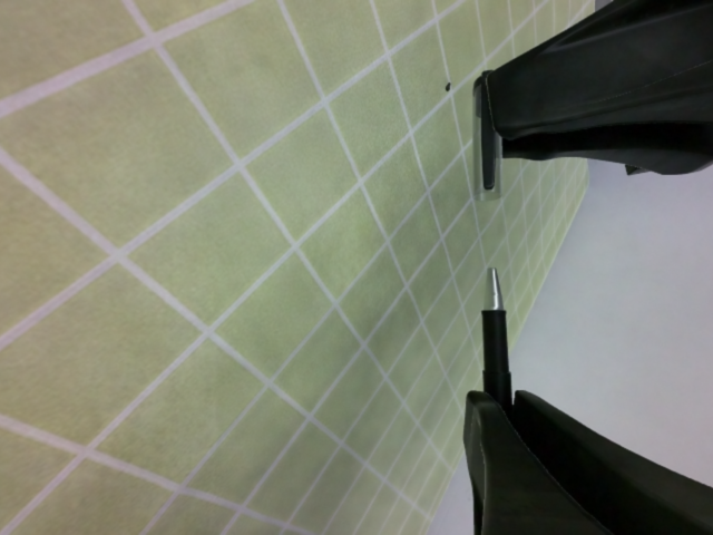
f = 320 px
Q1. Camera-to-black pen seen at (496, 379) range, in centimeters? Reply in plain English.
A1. Close to 10.8 centimetres.

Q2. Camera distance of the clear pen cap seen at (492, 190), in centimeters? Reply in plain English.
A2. It's 10.6 centimetres away.

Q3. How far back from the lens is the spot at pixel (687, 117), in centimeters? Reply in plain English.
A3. Approximately 8.8 centimetres.

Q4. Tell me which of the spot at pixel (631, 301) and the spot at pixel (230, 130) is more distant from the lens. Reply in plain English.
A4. The spot at pixel (631, 301) is further away.

